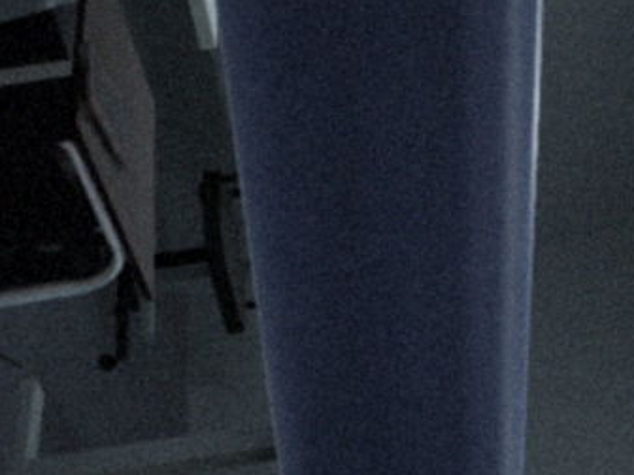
Checking: how far is the spot at pixel 476,327 from my camera right now?
[A] 0.027 metres [B] 0.013 metres
-> A
Give me the depth of the spot at pixel 278,131.
[A] 0.024 metres [B] 0.012 metres
-> A
the depth at the spot at pixel 340,321?
[A] 0.016 metres [B] 0.045 metres [C] 0.026 metres [D] 0.076 metres
-> C
Give an estimate of the distance between the spot at pixel 455,115 and the spot at pixel 340,321. Answer in m.
-> 0.006 metres
How far is the spot at pixel 451,474 from me, looking through this camera?
[A] 0.029 metres [B] 0.058 metres
-> A
Depth of the spot at pixel 329,313 from the viewer?
[A] 0.012 metres [B] 0.026 metres [C] 0.056 metres
-> B
